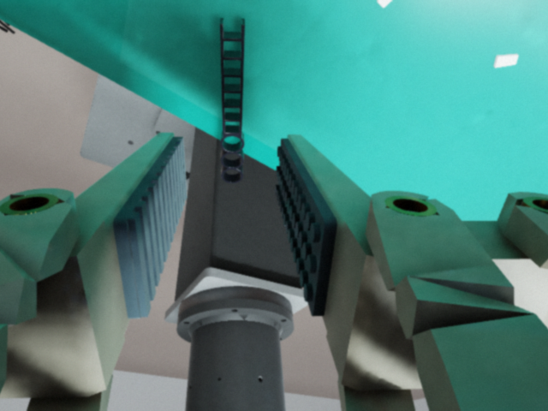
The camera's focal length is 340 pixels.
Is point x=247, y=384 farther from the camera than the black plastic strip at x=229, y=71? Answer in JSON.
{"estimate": true}
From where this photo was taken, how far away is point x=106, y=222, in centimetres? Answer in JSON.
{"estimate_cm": 4.6}
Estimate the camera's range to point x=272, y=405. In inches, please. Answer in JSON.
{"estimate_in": 12.5}
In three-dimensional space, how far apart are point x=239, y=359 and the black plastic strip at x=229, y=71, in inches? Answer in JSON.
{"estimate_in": 11.3}
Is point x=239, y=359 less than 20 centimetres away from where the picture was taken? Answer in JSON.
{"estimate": false}
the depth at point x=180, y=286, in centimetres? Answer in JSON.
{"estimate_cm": 42.7}
